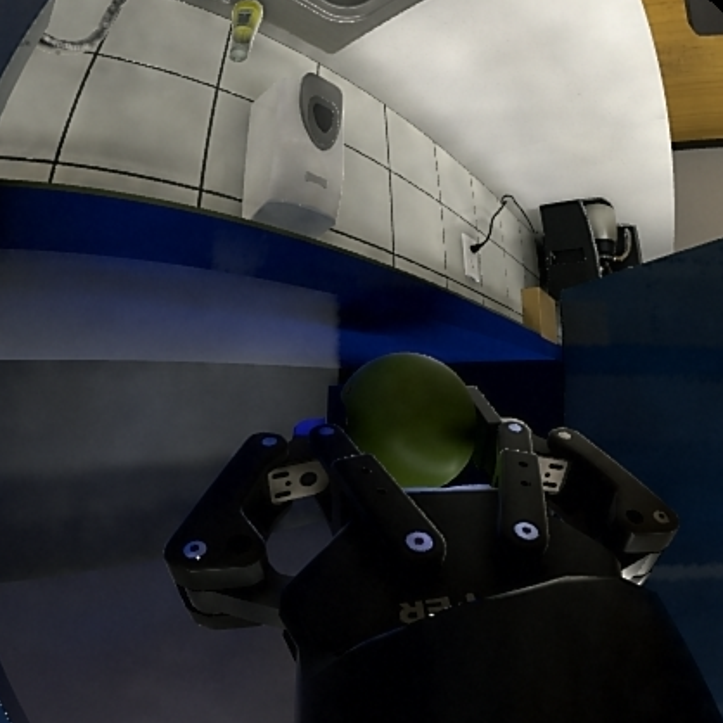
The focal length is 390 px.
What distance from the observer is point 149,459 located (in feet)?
1.238

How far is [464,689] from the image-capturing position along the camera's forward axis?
0.030 meters

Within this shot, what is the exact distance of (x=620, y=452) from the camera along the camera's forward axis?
0.920ft

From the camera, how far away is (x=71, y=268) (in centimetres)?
8.8

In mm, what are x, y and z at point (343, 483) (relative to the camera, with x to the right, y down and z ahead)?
(-4, 31, 95)

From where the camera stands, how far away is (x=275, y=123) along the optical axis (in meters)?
0.463

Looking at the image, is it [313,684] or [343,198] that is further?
[343,198]

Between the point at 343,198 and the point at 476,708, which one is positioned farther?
the point at 343,198

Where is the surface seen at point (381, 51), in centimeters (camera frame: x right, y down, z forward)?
(5.5, -63.4, 61.1)

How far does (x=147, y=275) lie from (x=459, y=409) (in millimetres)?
116

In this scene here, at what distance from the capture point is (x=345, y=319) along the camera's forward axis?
7.69 inches

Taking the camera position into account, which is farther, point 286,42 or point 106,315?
point 286,42

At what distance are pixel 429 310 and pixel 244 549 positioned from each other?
0.147 m

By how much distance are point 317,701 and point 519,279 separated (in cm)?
143.4

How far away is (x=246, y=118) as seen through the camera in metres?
0.515

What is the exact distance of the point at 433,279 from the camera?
0.856 meters

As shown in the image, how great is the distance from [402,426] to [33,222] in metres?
0.130
